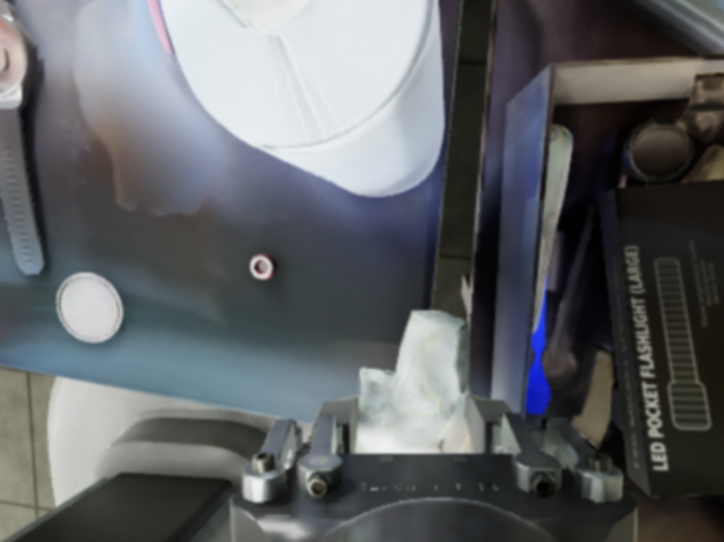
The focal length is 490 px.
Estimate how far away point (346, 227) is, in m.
0.276
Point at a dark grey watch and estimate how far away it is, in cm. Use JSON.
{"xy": [8, 82], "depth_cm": 28.3}
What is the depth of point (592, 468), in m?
0.110
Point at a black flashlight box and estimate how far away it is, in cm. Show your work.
Pixel: (672, 438)
Edges: (674, 182), (706, 494)
Apparent size = √((706 - 674)² + (494 - 182)²) = 314 px
Physical size ≈ 20.3 cm
Depth = focal length × physical size / apparent size = 490 × 20.3 / 314 = 31.7 cm
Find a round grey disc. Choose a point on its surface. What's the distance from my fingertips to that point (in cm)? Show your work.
Where the fingertips would meet: at (409, 400), depth ≈ 22.9 cm
Round grey disc: at (98, 301), depth ≈ 30.4 cm
Ahead = object depth - fingertip depth = 30.4 - 22.9 = 7.5 cm
Right of the fingertips ≈ -18.8 cm
Down from the fingertips ≈ -4.6 cm
Straight-line distance = √(ahead² + right² + down²) = √(7.5² + (-18.8)² + (-4.6)²) = 20.8 cm
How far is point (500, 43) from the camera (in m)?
0.375
